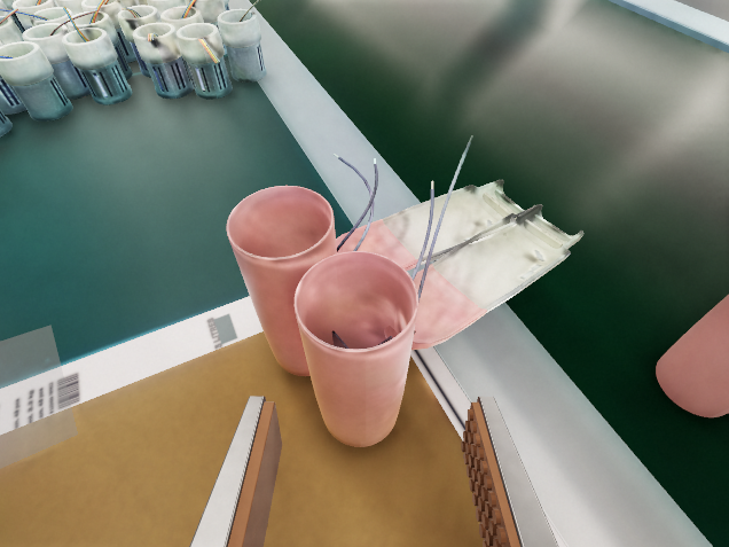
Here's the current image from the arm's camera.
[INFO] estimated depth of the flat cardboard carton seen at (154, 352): 9 inches
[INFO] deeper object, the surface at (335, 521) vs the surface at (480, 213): The surface at (480, 213)
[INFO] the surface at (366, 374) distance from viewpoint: 5 inches
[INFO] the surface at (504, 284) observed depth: 8 inches
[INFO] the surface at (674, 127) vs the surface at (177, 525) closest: The surface at (177, 525)
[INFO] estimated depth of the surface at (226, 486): 4 inches
